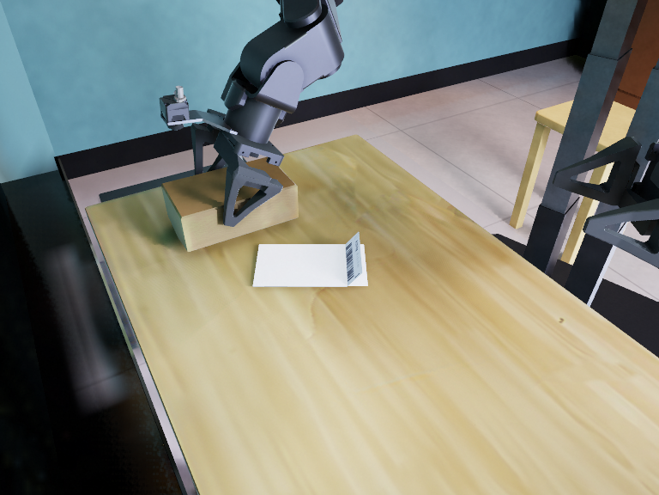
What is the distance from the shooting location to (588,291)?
3.354 feet

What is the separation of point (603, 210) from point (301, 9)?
0.653 meters

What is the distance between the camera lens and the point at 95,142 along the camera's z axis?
7.160 feet

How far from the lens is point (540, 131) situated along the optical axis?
1.716 meters

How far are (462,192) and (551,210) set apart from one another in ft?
3.847

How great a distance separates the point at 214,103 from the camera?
2.357 metres

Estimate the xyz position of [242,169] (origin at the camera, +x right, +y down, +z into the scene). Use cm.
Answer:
(-9.4, -8.4, 56.8)

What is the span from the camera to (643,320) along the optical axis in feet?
4.095

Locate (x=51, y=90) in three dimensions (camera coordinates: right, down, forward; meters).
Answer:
(-1.052, -0.593, 1.993)

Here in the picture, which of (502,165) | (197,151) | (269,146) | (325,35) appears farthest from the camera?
(502,165)

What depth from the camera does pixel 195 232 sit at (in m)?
0.619

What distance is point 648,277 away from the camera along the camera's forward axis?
5.748 feet

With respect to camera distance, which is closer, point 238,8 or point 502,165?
point 238,8

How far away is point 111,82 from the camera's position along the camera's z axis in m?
2.087

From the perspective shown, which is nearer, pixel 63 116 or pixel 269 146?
pixel 269 146

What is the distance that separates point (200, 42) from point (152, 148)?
0.498 metres

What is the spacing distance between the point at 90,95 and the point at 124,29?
29.1 centimetres
